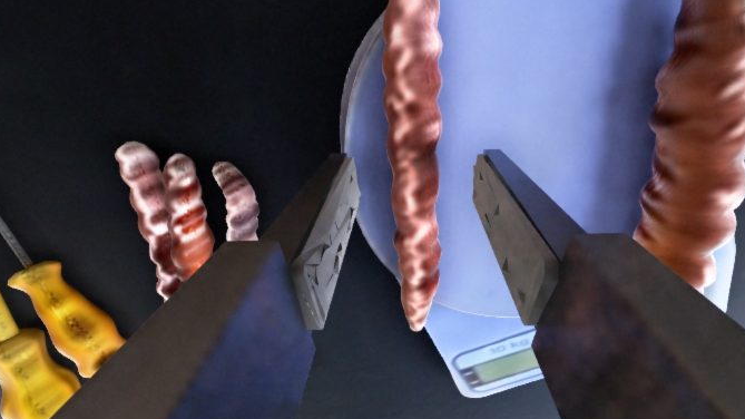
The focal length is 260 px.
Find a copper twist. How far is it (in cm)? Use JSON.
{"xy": [415, 8], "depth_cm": 6.5}
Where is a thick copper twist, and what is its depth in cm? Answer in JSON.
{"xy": [721, 46], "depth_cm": 6.5}
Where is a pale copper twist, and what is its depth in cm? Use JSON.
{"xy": [231, 176], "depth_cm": 12.8}
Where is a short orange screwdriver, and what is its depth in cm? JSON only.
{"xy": [74, 314], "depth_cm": 14.7}
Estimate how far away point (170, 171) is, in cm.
12.3
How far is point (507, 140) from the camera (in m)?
0.089
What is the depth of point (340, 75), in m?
0.122
